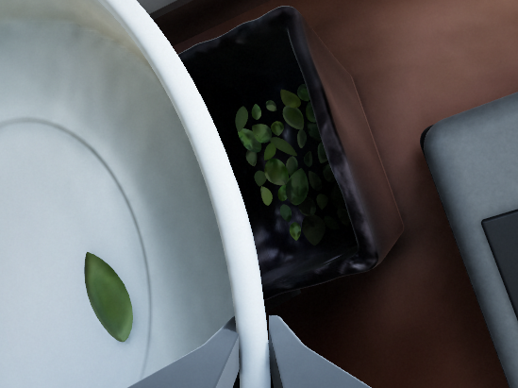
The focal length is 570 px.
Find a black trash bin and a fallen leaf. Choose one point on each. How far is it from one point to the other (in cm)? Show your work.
Black trash bin: at (280, 54), depth ≈ 75.1 cm
Fallen leaf: at (275, 177), depth ≈ 79.8 cm
Difference across the image ≈ 16.4 cm
Depth difference = 79.8 − 75.1 = 4.7 cm
Straight-line distance = √(difference across the image² + depth difference²) = √(16.4² + 4.7²) = 17.1 cm
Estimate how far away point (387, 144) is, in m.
0.933
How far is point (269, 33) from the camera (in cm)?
68.7
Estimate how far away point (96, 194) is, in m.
0.229
